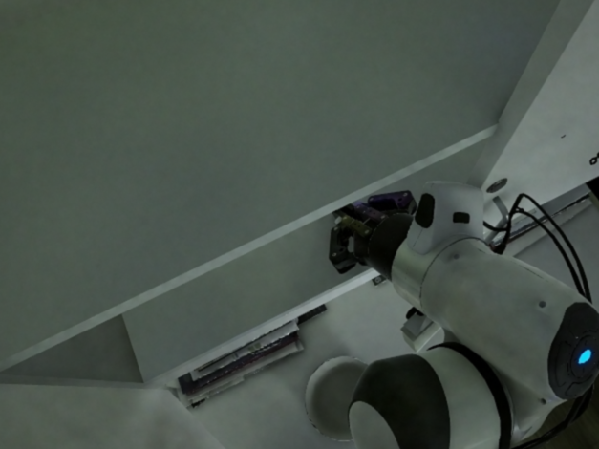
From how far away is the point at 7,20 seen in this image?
0.45 meters

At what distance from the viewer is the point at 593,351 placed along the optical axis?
0.32m

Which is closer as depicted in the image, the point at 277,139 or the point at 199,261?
the point at 199,261

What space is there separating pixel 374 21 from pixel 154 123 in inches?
8.57

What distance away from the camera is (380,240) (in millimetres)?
481

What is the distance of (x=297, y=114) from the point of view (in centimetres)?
39.4

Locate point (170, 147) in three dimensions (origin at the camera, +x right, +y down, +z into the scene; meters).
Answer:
(-0.107, -0.065, 0.396)

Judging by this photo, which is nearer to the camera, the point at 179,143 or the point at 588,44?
the point at 588,44

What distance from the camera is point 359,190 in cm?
36.5

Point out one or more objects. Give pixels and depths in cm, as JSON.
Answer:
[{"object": "thin book", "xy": [195, 374], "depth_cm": 108.6}]

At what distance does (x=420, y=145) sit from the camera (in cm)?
37.0

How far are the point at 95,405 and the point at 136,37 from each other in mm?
341

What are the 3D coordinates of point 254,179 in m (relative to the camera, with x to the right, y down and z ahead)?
(-0.035, -0.037, 0.377)

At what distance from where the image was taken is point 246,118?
1.304 ft

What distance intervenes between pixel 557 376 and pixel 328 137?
0.25m

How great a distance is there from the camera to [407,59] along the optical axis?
0.40 meters

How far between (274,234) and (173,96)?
157 mm
